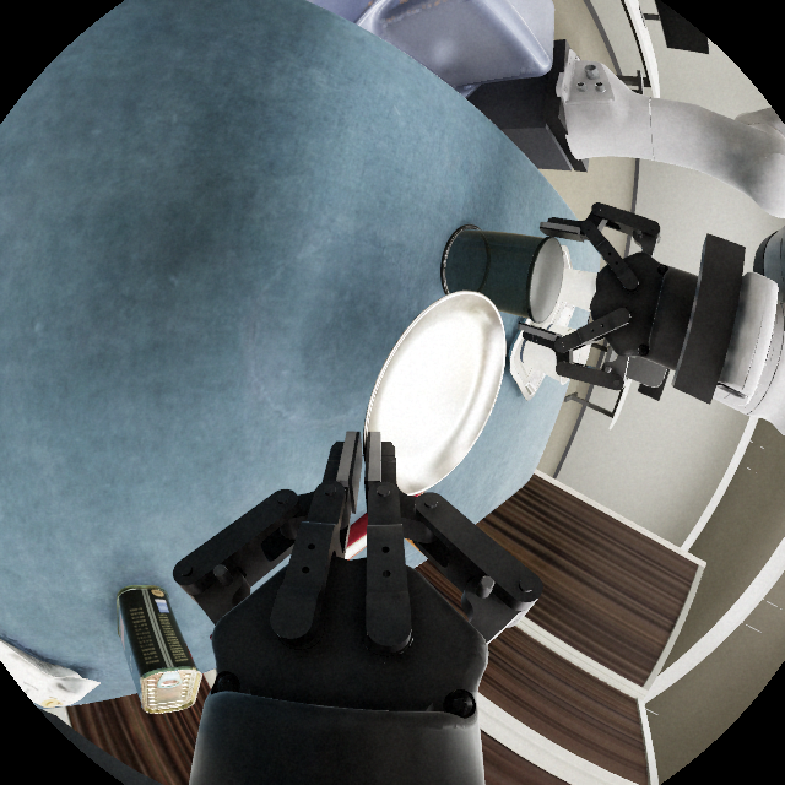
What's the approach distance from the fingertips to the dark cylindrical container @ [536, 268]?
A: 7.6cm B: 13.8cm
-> B: 13.8cm
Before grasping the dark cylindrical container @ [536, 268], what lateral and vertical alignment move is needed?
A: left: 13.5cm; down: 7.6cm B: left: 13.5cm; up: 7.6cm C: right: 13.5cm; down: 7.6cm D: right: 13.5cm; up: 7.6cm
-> D: right: 13.5cm; up: 7.6cm
